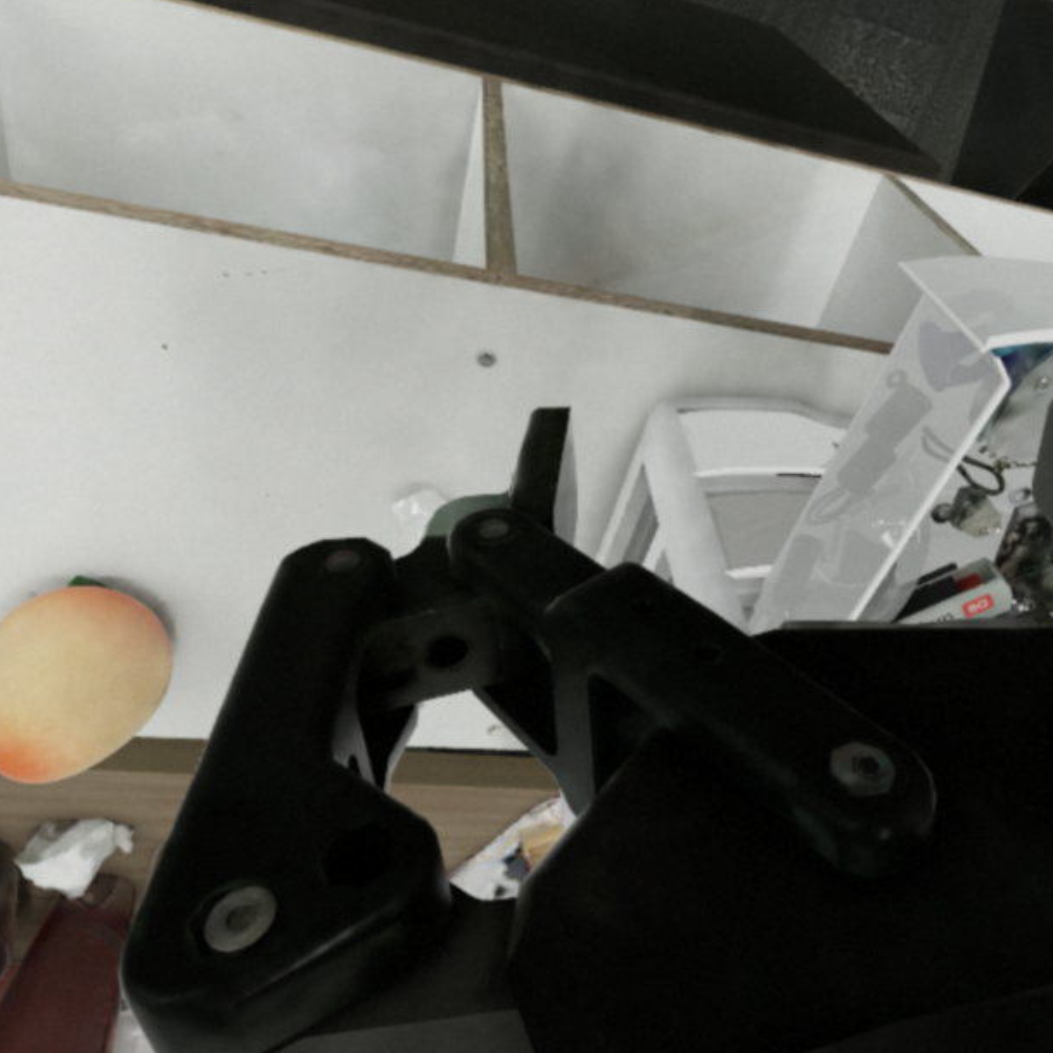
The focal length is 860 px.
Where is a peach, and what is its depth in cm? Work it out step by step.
Location: (82, 676)
Opposite edges: (17, 607), (113, 751)
Apparent size = sqrt((113 - 17)^2 + (751 - 607)^2) = 173 px
True size: about 7.2 cm
Distance from the camera = focal length * true size / apparent size = 860 * 7.2 / 173 = 35.8 cm
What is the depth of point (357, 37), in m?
0.56
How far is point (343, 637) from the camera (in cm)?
9.5
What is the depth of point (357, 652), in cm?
9.6
